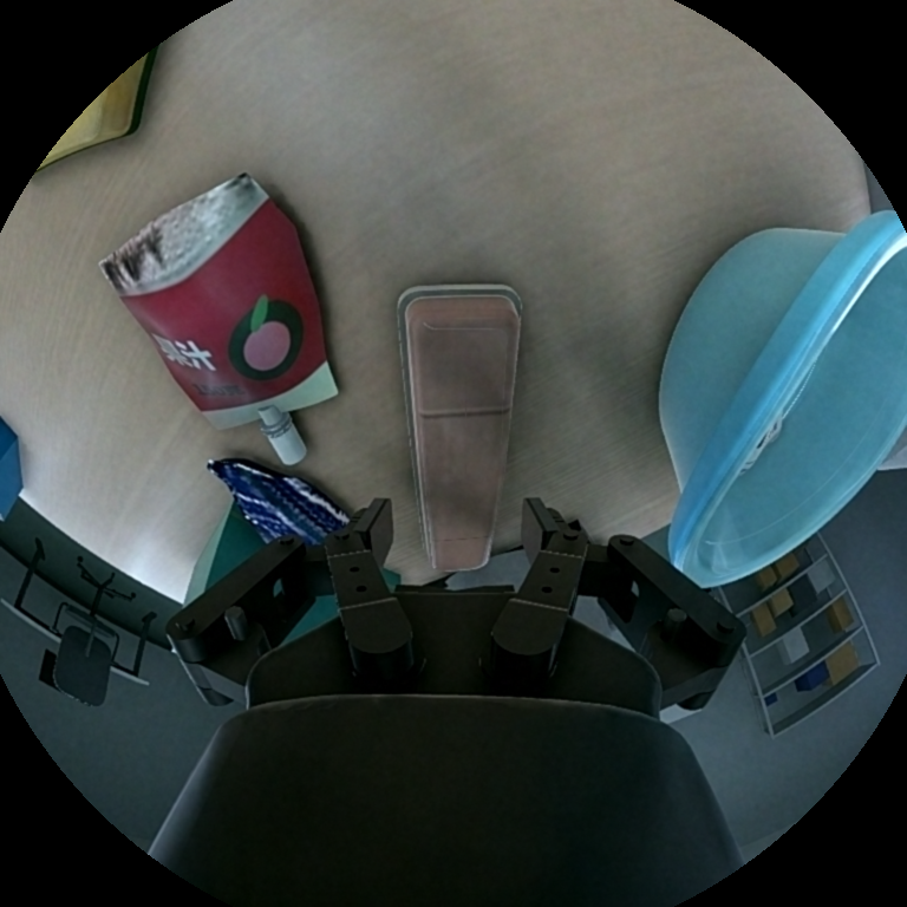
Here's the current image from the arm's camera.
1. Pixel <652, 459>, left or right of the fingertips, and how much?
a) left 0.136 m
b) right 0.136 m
b
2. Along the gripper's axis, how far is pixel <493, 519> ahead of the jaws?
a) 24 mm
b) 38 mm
b
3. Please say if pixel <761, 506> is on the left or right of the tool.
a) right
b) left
a
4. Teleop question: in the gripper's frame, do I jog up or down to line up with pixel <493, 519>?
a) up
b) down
b
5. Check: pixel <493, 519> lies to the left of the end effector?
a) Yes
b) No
b
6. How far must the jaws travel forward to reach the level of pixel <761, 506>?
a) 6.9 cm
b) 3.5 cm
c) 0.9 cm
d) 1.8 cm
b
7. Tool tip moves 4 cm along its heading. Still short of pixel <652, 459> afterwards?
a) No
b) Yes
b
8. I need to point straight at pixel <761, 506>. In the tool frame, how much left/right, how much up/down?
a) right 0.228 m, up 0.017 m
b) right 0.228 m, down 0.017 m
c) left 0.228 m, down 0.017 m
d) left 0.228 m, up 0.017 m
b
